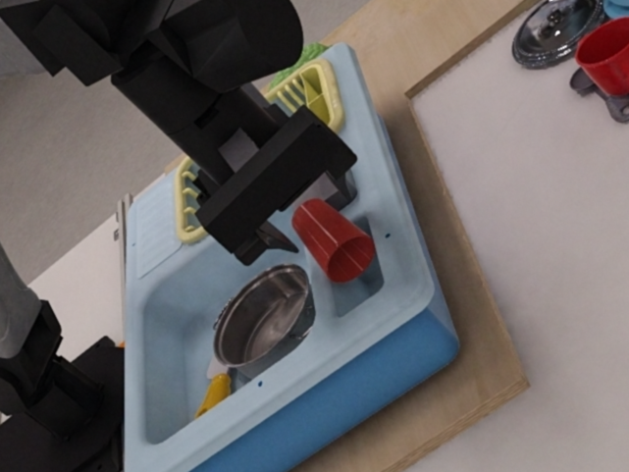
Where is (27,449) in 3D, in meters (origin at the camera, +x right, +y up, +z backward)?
(-0.276, -0.206, -1.205)

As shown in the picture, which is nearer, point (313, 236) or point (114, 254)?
point (313, 236)

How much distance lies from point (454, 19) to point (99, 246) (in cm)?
50.3

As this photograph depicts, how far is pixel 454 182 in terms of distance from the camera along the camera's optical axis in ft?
3.504

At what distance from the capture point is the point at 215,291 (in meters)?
1.095

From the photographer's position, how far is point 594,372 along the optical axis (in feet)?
2.705

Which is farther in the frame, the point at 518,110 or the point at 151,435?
the point at 518,110

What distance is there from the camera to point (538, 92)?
1.073 metres

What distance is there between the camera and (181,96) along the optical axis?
30.61 inches

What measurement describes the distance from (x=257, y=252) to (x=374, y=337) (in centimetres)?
10.4

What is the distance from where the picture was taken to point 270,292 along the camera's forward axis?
3.426ft

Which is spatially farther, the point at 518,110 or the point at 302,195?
the point at 518,110

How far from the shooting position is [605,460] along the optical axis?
77.2 centimetres

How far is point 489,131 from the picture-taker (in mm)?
1084

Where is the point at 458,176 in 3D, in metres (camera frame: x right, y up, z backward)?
(0.122, 0.051, -1.070)

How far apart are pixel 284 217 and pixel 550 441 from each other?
1.118 ft

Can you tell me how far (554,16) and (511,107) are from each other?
9.1 centimetres
